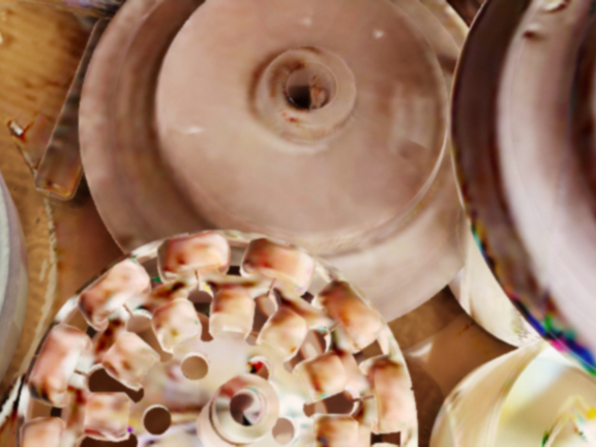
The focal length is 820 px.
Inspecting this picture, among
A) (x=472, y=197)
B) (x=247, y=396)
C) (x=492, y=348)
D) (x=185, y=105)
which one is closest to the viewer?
(x=247, y=396)

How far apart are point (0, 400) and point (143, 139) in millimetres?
122

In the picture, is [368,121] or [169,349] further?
[368,121]

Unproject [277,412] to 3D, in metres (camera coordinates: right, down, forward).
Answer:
(-0.004, 0.040, 0.172)

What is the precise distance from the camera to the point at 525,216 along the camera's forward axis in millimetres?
234

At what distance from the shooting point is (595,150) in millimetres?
225

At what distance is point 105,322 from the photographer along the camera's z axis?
252 mm

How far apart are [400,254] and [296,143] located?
6.0cm

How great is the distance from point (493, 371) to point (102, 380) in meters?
0.156

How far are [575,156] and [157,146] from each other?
0.522 feet

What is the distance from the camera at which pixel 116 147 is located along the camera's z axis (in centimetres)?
32.2

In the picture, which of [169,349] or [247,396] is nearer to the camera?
[247,396]

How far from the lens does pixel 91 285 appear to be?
0.246 metres

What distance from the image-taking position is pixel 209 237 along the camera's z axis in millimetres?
254

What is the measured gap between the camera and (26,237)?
1.147 feet

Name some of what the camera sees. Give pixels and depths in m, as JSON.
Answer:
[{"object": "copper stator", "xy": [272, 269], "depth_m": 0.253}]

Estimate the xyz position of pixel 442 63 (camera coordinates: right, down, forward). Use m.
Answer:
(0.061, -0.067, 0.347)

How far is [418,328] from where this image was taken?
363 mm
